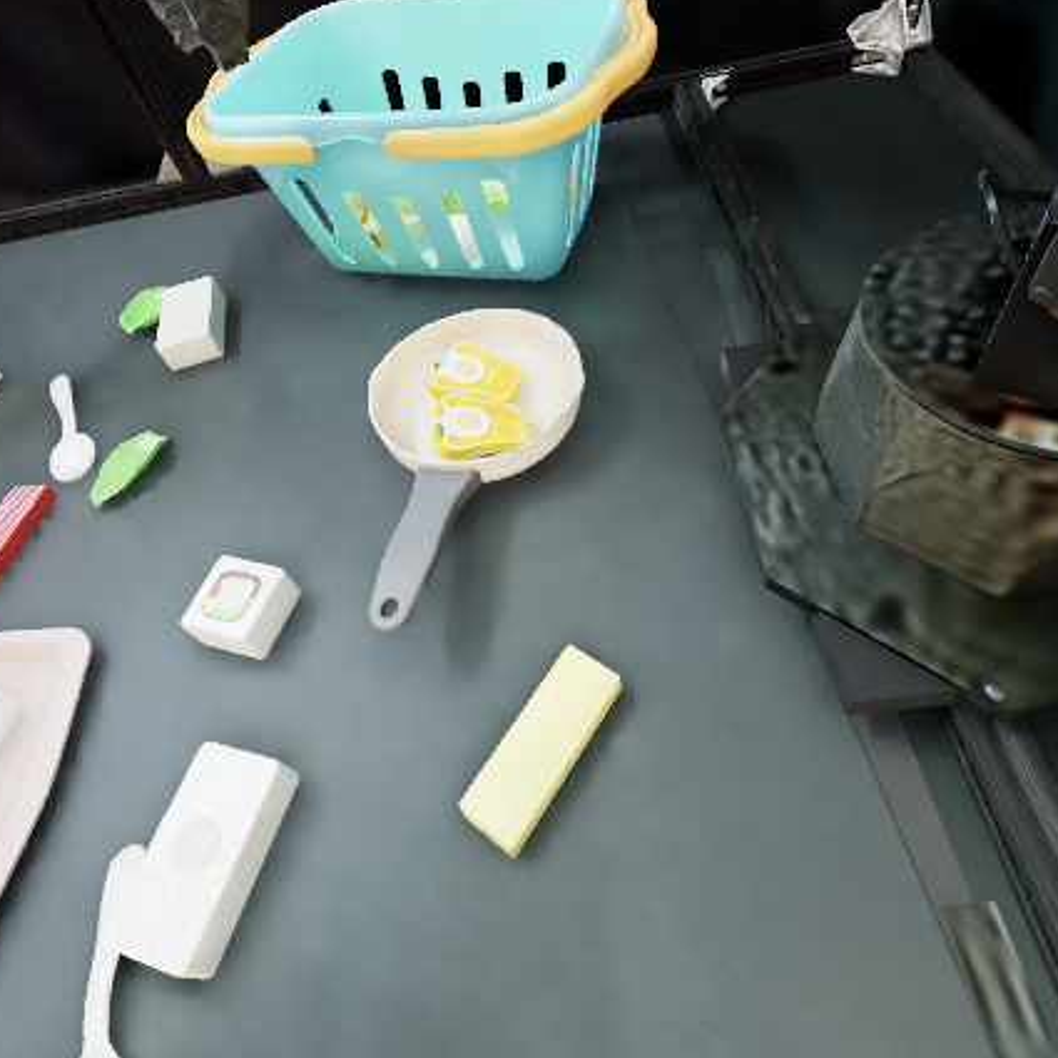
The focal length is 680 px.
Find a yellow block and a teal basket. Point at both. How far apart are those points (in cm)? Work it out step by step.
Yellow block: at (546, 758), depth ≈ 25.9 cm
Teal basket: at (302, 65), depth ≈ 48.3 cm
Gap across the image ≈ 42.9 cm
Depth gap = 48.3 − 25.9 = 22.4 cm
Total distance = √(gap across the image² + depth gap²) = √(42.9² + 22.4²) = 48.4 cm
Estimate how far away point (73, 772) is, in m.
0.301
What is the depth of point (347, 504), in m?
0.369
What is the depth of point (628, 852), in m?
0.245
